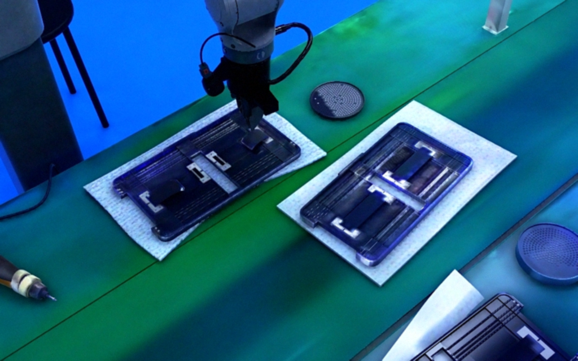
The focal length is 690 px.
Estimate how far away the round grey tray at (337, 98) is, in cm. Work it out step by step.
True size ≈ 10.2 cm
Edges: (309, 100), (365, 100)
Size in pixels = 365 - 309 = 56 px
Depth = focal length × true size / size in pixels = 690 × 10.2 / 56 = 125.7 cm
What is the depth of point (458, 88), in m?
1.281
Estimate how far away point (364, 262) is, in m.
1.014
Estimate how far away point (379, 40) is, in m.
1.378
